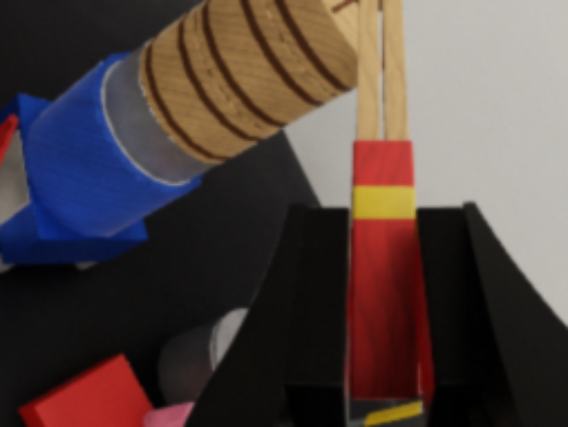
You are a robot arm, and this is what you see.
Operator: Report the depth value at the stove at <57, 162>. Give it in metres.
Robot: 0.249 m
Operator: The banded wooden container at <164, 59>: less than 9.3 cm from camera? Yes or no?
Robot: no
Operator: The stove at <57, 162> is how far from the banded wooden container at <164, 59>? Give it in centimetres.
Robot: 8.2 cm
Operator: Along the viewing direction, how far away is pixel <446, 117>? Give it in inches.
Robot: 25.5 in
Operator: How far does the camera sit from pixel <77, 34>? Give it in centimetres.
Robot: 42.9 cm
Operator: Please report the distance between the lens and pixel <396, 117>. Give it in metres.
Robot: 0.127 m
